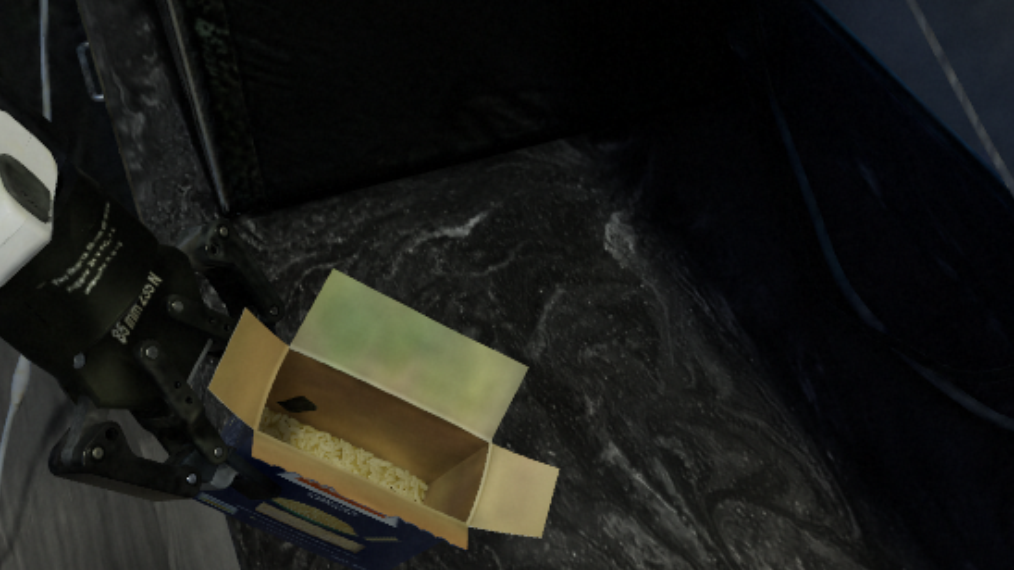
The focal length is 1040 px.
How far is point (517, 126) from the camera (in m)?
0.91
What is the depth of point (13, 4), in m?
1.39
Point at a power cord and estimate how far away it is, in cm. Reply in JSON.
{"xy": [768, 82], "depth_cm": 96.6}
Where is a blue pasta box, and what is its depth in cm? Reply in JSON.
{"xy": [452, 391], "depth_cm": 50.2}
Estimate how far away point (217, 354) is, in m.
0.51
